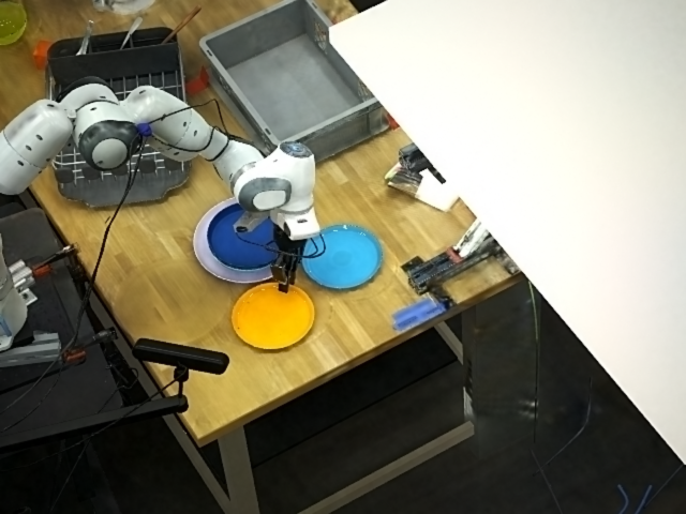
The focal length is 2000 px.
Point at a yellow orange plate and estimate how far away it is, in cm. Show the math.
Position in the image: (270, 318)
Edge pixels: (231, 315), (314, 315)
Apparent size = 314 - 231 = 83 px
True size: about 17.8 cm
Depth = focal length * true size / apparent size = 2000 * 17.8 / 83 = 428.9 cm
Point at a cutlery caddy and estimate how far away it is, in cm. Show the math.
Position in the image: (95, 59)
Edge pixels: (49, 63), (178, 46)
Apparent size = sqrt((178 - 49)^2 + (63 - 46)^2) = 130 px
True size: about 30.0 cm
Depth = focal length * true size / apparent size = 2000 * 30.0 / 130 = 461.5 cm
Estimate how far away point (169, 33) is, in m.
4.63
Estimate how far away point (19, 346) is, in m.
4.15
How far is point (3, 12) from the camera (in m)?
4.87
